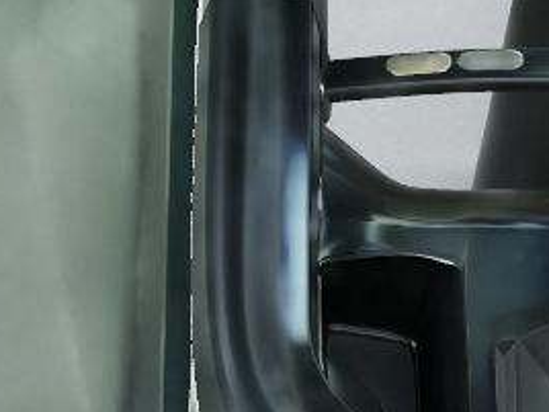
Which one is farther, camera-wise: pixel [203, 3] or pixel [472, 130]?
Pixel [472, 130].
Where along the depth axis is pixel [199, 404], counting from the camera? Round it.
2.4 meters.
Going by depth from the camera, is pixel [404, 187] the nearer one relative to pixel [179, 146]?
Yes.
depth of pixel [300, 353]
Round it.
2.4 meters.
